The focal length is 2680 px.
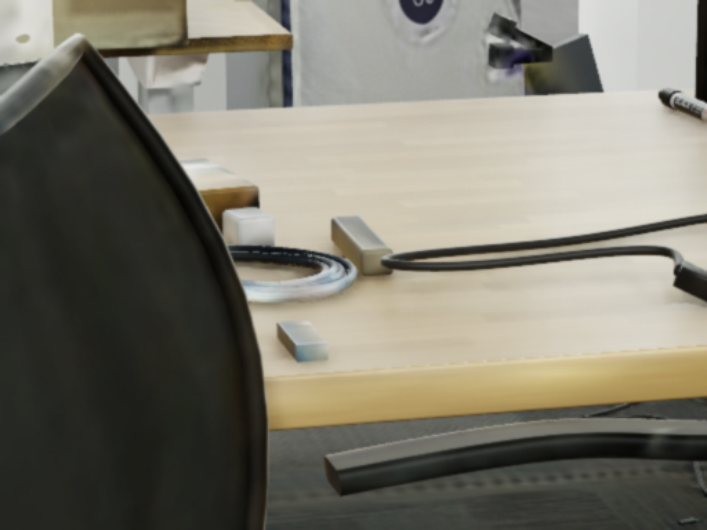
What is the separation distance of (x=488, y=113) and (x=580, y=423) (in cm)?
87.5

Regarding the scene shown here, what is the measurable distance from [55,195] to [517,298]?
1.496 feet

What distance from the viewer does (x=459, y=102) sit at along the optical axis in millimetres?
2658

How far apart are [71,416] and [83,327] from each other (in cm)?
5.4

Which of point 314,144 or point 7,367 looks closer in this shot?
point 7,367

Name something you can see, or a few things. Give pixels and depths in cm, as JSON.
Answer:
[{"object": "cable coil", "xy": [341, 279], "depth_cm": 194.1}, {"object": "small rectangular block", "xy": [292, 336], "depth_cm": 178.7}, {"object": "black marker", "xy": [681, 101], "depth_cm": 258.2}]

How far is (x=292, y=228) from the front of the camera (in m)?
2.142

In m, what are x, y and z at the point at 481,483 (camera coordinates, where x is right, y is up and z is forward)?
(0.181, -0.311, 3.798)

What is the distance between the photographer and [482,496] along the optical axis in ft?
12.290

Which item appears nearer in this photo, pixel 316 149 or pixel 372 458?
pixel 372 458

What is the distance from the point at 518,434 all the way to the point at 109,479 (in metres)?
0.295

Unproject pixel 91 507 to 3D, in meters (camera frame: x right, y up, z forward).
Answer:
(-0.155, -0.143, 1.581)

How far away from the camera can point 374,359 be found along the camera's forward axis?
1776 millimetres

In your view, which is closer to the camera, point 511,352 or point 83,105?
point 83,105

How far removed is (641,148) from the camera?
7.995 feet

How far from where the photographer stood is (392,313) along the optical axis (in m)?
1.887

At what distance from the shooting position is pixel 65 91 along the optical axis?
1.630 metres

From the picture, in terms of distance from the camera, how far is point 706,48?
257.8cm
